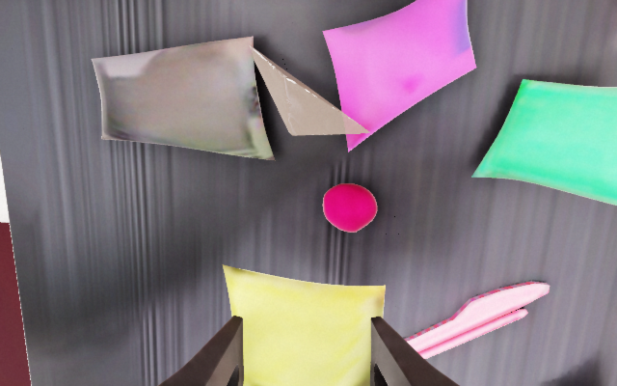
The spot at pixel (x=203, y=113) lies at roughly 15 cm from the camera.
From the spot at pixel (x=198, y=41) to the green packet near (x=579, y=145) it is 17 cm.
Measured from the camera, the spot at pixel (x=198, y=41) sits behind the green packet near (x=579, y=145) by 3 cm.
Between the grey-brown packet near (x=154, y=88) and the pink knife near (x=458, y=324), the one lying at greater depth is the pink knife.
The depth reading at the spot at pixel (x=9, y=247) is 89 cm.
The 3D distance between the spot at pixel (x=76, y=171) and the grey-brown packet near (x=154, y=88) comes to 7 cm.
